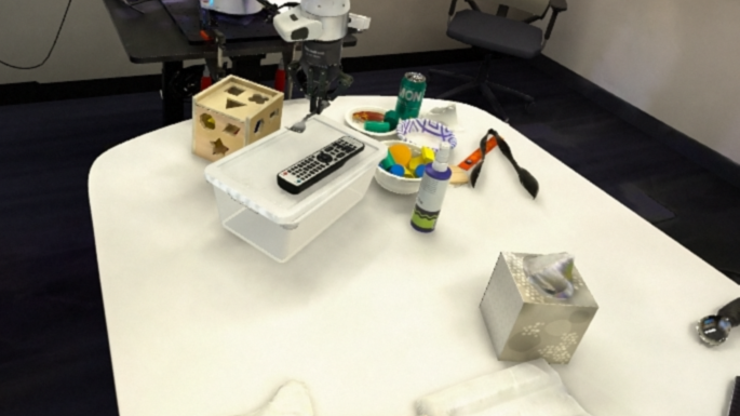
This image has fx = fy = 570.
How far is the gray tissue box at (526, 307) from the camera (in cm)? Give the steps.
Real span ≈ 19.6 cm
Endpoints: (478, 307), (599, 307)
Span in pixels = 599 − 478 = 121 px
Depth = focal length × real span ÷ span in pixels = 570 × 19.6 ÷ 121 = 92.3 cm
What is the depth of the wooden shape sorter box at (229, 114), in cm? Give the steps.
Real span ≈ 20.5 cm
Endpoints: (192, 133), (278, 90)
Span in pixels = √((278 − 192)² + (133 − 90)²) = 96 px
Depth = focal length × real span ÷ span in pixels = 570 × 20.5 ÷ 96 = 121.7 cm
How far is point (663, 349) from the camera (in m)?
0.957
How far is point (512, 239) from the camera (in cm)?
115.2
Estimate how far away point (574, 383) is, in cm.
87.4
